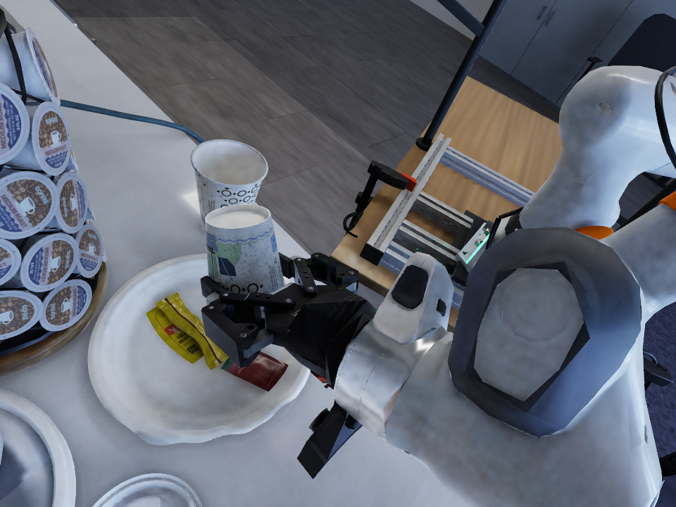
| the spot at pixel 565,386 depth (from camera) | 7.0 inches. |
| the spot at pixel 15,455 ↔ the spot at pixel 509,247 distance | 15.6 inches. |
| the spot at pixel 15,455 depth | 12.3 inches. |
